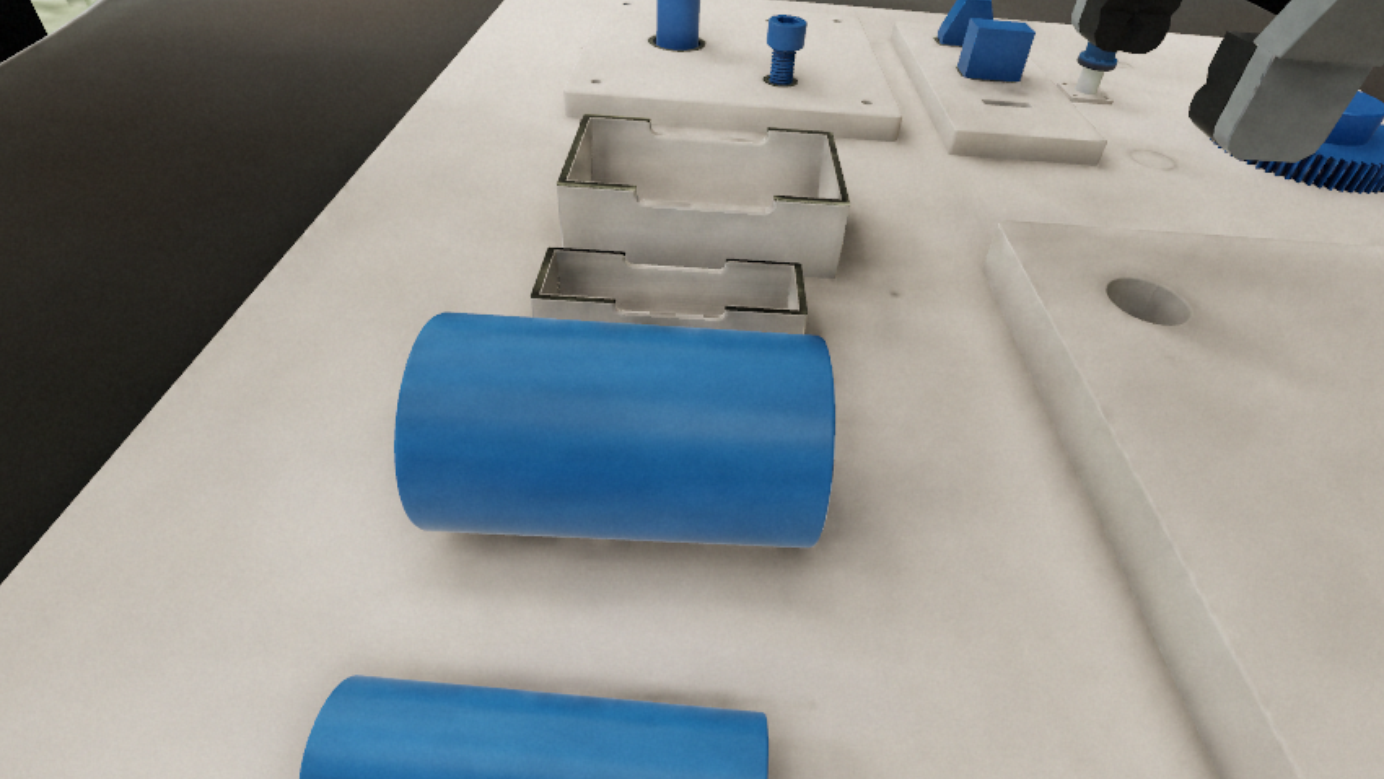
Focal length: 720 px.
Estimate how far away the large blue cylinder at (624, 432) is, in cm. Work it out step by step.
Physical size: about 5.7 cm
Endpoints: (395, 418), (834, 446)
Size in the image = sqrt((834 - 395)^2 + (446 - 418)^2) = 440 px
Depth = focal length * physical size / size in the image = 720 * 5.7 / 440 = 9.3 cm
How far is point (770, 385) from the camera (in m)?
0.098
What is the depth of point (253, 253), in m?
0.177
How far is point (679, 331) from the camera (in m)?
0.105
